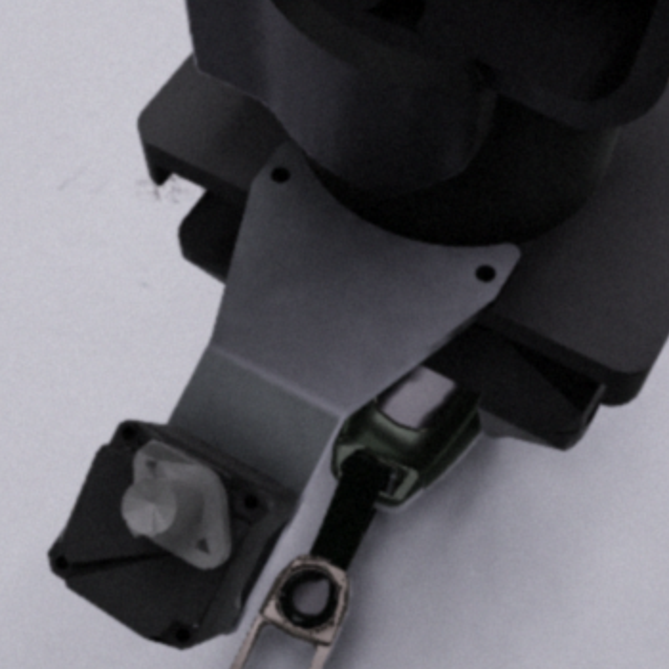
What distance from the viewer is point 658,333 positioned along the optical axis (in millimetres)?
185

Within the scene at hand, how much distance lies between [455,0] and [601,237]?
0.190 ft

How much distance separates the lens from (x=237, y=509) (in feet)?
0.517

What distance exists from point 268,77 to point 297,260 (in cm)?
3.1

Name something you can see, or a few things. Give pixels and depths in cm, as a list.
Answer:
- dark car key fob (402, 415): 28.2 cm

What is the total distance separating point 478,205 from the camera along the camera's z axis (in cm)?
18.1

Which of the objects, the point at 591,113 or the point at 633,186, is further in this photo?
the point at 633,186

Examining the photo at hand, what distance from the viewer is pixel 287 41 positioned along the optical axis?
0.160 m

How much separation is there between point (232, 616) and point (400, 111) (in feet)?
0.258

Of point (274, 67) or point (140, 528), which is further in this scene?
point (274, 67)

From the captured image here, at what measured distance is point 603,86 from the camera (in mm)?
145

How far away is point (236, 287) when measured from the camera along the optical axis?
0.186m

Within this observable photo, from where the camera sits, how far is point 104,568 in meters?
0.159

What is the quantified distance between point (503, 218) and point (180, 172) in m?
0.061

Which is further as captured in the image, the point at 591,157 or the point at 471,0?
the point at 591,157

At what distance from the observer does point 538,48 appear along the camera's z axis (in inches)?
5.88

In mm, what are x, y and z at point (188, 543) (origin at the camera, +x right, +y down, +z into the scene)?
(-20, 29, 154)

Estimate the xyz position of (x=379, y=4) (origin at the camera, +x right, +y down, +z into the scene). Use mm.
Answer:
(6, -45, 154)
